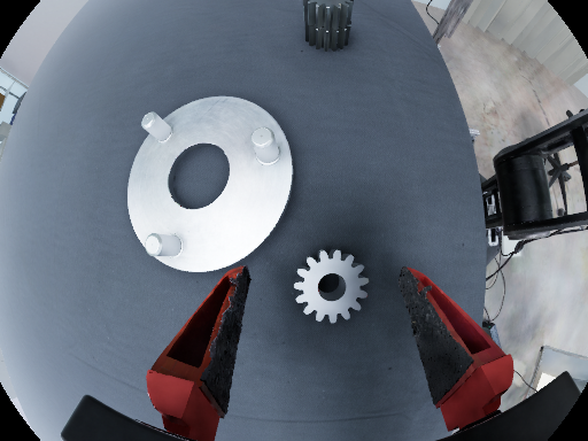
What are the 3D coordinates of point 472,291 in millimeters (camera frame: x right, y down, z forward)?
(141, 56, 139)

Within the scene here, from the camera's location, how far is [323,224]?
0.15 meters

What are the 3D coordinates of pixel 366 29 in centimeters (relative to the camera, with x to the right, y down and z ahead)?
(7.6, -20.0, 17.6)

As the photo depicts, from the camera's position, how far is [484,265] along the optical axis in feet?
0.46

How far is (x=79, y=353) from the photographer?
14.7cm

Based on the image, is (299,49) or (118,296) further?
(299,49)

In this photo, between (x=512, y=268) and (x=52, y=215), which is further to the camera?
(x=512, y=268)

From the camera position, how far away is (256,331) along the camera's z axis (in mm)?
145

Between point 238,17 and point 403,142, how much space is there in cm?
22.9

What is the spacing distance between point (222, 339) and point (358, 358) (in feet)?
0.40

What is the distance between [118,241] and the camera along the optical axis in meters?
0.16

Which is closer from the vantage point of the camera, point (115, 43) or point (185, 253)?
point (185, 253)

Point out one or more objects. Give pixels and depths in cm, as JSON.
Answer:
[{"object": "silver carrier disc", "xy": [193, 248], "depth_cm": 14.7}, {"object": "silver planetary gear", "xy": [331, 300], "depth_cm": 12.2}]

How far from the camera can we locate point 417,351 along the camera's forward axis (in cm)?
13.6

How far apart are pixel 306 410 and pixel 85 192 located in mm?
286

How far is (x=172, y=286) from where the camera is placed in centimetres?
15.2

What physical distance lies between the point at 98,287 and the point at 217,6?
351 millimetres

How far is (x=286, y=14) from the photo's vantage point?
0.602ft
